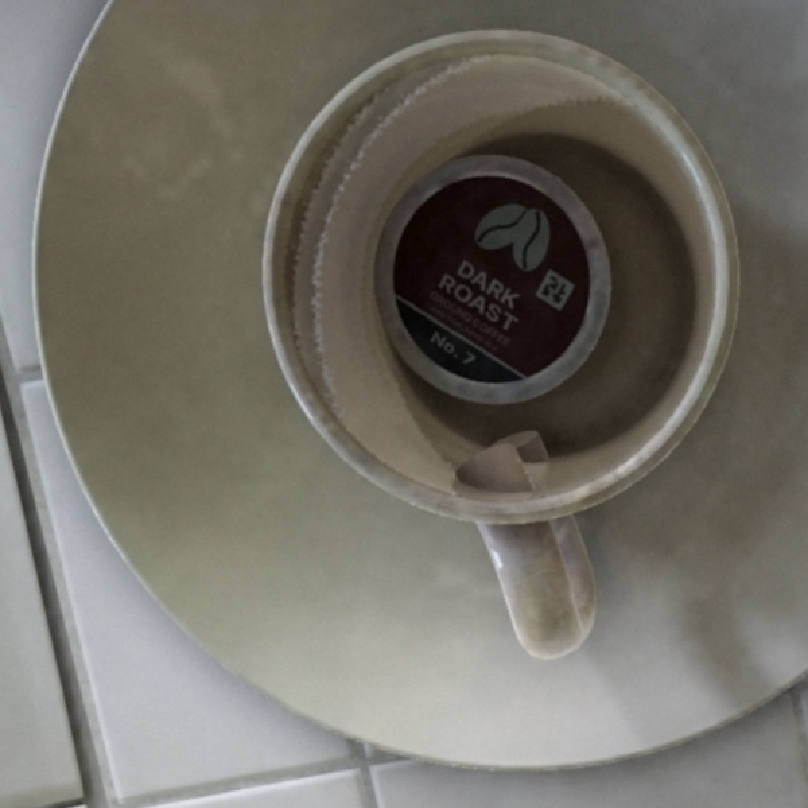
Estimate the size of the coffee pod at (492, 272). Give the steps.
Real size ≈ 4.9 cm
Endpoints: (492, 155), (492, 403)
Size in pixels = 403 - 155 = 248 px
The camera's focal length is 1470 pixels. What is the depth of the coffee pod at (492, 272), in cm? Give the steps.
Depth = focal length × real size / size in pixels = 1470 × 4.9 / 248 = 29.0 cm
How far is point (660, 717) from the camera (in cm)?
35.0
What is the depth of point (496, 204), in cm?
29.6
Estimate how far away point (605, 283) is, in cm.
29.7
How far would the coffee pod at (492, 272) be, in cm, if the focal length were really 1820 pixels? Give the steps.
Depth = focal length × real size / size in pixels = 1820 × 4.9 / 248 = 36.0 cm
